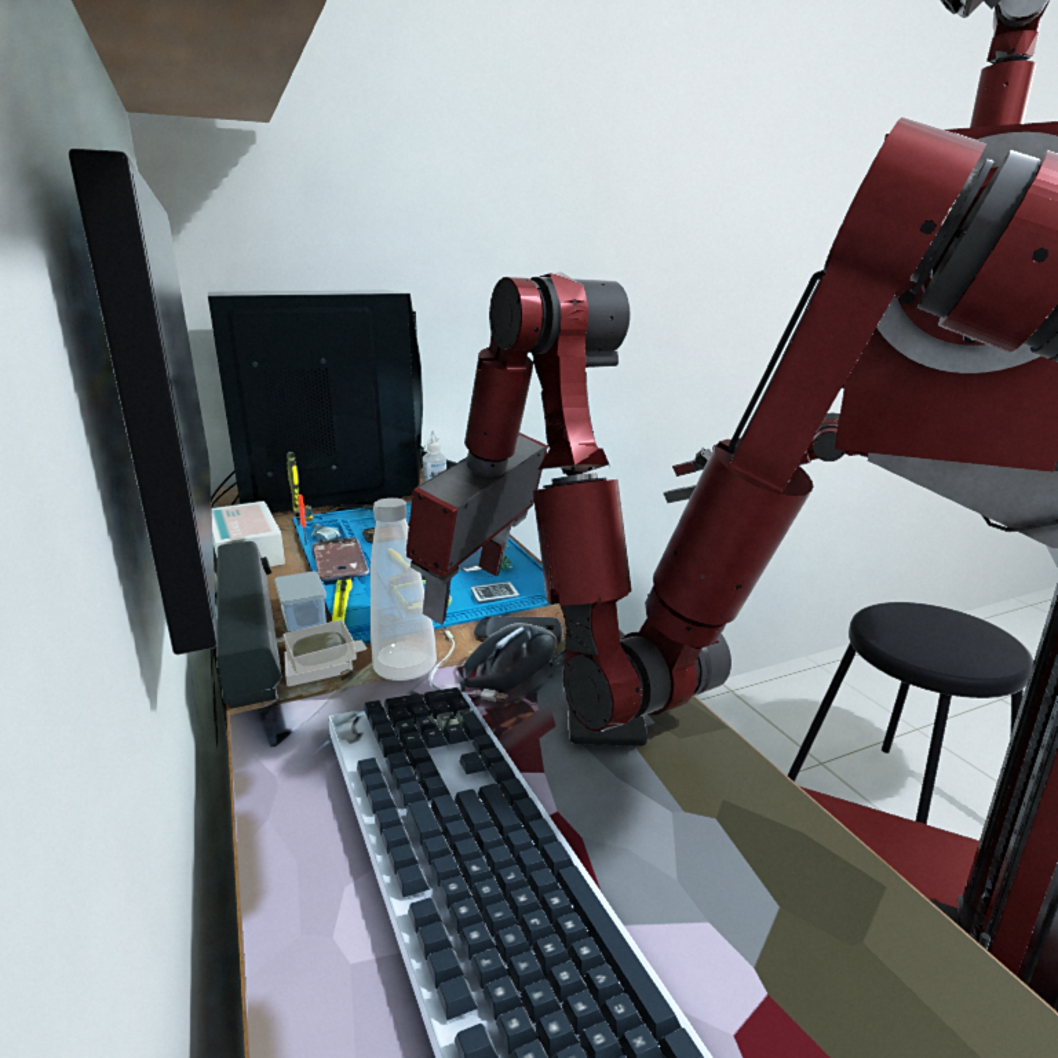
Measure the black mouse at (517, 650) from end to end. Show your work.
True size ≈ 10.8 cm
Opposite edges: (469, 687), (546, 629)
Size in pixels = sqrt((546 - 469)^2 + (687 - 629)^2) = 96 px
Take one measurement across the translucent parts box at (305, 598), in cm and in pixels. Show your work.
True size ≈ 5.2 cm
Opposite edges: (281, 605), (326, 593)
Size in pixels = sqrt((326 - 281)^2 + (605 - 593)^2) = 47 px
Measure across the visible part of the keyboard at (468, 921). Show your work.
True size ≈ 13.0 cm
Opposite edges: (405, 965), (572, 851)
Size in pixels = sqrt((572 - 405)^2 + (965 - 851)^2) = 202 px
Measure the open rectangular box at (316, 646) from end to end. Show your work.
True size ≈ 6.9 cm
Opposite edges: (288, 654), (352, 638)
Size in pixels = sqrt((352 - 288)^2 + (654 - 638)^2) = 66 px
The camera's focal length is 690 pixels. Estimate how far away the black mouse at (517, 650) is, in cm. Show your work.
Distance from the camera = focal length * true size / size in pixels = 690 * 10.8 / 96 = 77.6 cm
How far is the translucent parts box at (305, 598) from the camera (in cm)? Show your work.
Distance from the camera = focal length * true size / size in pixels = 690 * 5.2 / 47 = 76.3 cm
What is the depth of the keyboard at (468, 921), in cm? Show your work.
Distance from the camera = focal length * true size / size in pixels = 690 * 13.0 / 202 = 44.4 cm
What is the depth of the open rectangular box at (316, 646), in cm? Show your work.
Distance from the camera = focal length * true size / size in pixels = 690 * 6.9 / 66 = 72.1 cm
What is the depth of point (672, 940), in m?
0.446
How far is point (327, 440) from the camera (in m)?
1.182
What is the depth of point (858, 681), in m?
2.200
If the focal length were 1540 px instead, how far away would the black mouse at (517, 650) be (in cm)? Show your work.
Distance from the camera = focal length * true size / size in pixels = 1540 * 10.8 / 96 = 173.2 cm
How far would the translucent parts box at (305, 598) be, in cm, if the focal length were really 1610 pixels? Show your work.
Distance from the camera = focal length * true size / size in pixels = 1610 * 5.2 / 47 = 178.1 cm
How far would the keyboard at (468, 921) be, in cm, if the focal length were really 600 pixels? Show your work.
Distance from the camera = focal length * true size / size in pixels = 600 * 13.0 / 202 = 38.6 cm
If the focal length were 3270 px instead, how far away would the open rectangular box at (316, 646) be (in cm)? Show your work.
Distance from the camera = focal length * true size / size in pixels = 3270 * 6.9 / 66 = 341.9 cm
